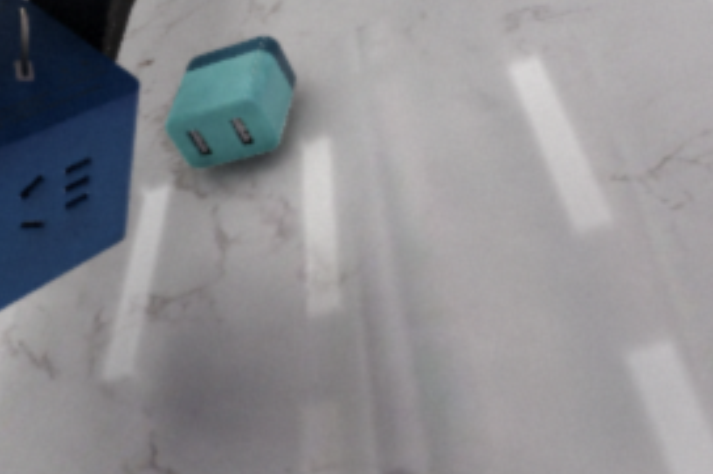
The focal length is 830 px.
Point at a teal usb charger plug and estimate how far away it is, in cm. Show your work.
Location: (218, 116)
Opposite edges: (167, 119), (295, 85)
Size in the image = √((295 - 167)² + (119 - 85)²) = 132 px
Real size ≈ 5.3 cm
Distance from the camera = focal length · real size / size in the image = 830 · 5.3 / 132 = 33.3 cm
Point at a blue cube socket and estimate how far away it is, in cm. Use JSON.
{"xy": [11, 92], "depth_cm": 21.1}
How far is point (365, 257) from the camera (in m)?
0.252
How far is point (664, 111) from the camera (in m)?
0.246
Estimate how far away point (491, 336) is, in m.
0.211
